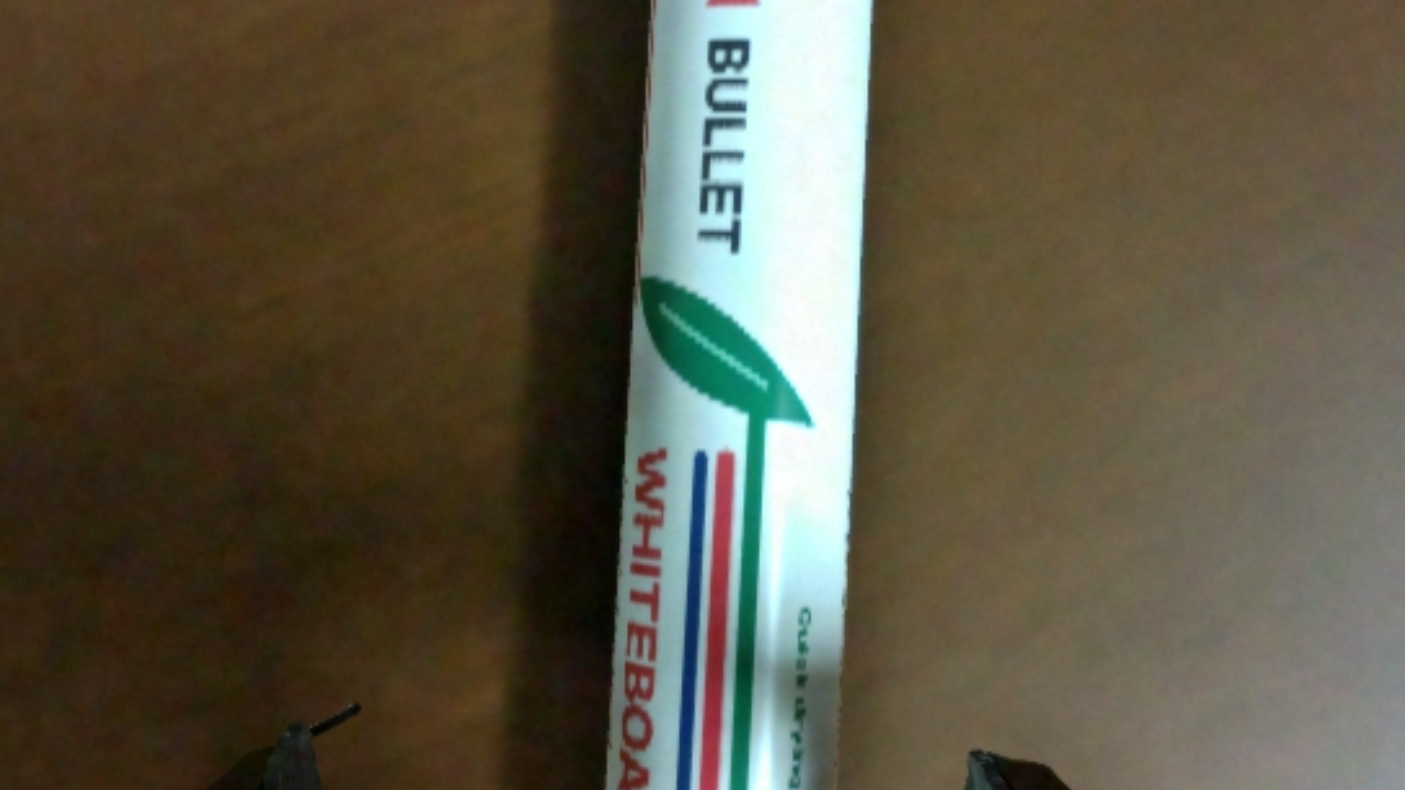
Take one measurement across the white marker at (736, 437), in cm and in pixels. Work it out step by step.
Real span ~ 1.5 cm
Opposite edges: (628, 431), (851, 444)
Apparent span = sqrt((851 - 628)**2 + (444 - 431)**2) = 223 px
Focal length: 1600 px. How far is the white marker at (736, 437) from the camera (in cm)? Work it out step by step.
Distance = focal length * real span / apparent span = 1600 * 1.5 / 223 = 10.8 cm
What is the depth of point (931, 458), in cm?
11.9
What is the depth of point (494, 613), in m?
0.119
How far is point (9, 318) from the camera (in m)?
0.119
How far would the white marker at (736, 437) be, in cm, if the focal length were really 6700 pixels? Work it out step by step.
Distance = focal length * real span / apparent span = 6700 * 1.5 / 223 = 45.1 cm
